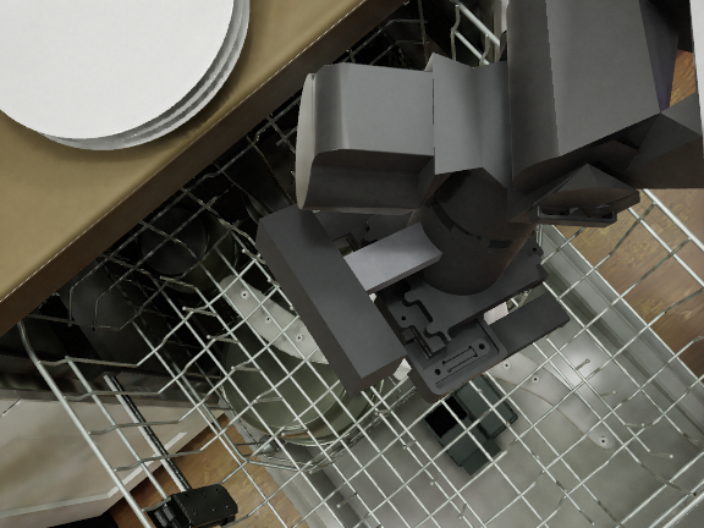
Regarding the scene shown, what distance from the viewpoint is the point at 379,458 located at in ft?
3.99

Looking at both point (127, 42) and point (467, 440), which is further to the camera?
point (467, 440)

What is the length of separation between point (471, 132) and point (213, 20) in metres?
0.31

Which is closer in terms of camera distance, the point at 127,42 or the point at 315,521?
the point at 127,42

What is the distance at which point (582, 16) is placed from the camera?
0.843ft

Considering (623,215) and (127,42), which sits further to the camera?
(623,215)

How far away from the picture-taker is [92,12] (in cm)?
58.0

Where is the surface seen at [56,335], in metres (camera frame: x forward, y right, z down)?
(0.855, -0.321, 0.078)

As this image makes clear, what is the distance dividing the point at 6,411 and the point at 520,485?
2.390ft

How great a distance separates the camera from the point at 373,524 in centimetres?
119.5

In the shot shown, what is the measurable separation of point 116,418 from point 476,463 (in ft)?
1.71

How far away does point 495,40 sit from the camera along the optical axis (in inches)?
27.28

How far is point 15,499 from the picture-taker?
1.04 m

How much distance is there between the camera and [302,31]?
0.58 metres

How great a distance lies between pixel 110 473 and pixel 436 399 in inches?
15.68

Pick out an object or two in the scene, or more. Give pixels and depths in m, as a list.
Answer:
- dishwasher rack (187, 509): 0.720 m

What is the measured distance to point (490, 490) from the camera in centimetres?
116.8

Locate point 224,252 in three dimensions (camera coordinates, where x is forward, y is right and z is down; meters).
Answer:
(1.220, -0.199, -0.018)
